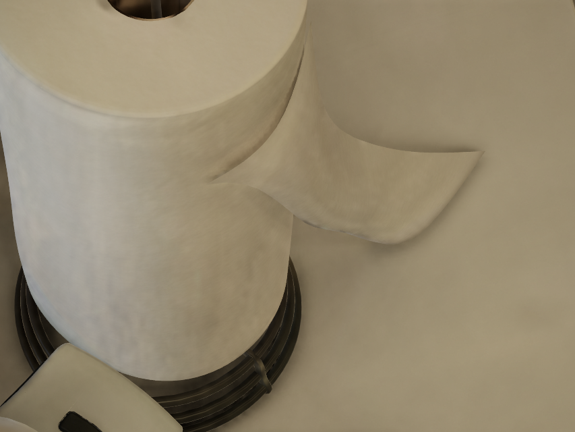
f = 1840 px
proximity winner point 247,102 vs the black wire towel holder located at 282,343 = point 247,102
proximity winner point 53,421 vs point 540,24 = point 53,421
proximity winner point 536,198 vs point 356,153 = point 356,153
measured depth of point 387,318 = 1099 mm
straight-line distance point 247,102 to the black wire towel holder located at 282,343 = 295 mm
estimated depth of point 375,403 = 1072 mm
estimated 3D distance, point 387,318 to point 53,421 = 390 mm
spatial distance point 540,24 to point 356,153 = 273 mm
